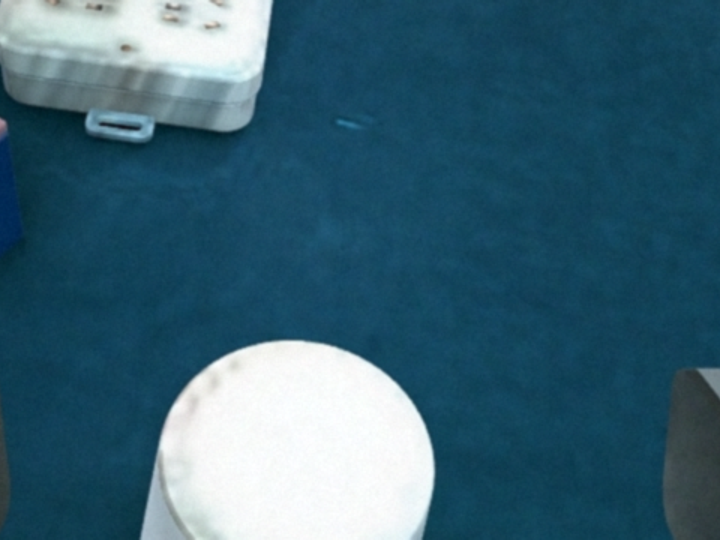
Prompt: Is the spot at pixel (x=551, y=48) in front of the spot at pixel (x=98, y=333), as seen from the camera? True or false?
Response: false

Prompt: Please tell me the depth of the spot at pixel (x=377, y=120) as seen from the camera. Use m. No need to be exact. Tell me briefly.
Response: 0.38 meters.

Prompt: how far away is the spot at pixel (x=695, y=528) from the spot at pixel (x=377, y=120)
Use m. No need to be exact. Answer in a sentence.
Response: I get 0.28 meters.

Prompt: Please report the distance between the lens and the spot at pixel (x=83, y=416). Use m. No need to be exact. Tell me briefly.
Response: Roughly 0.28 meters.

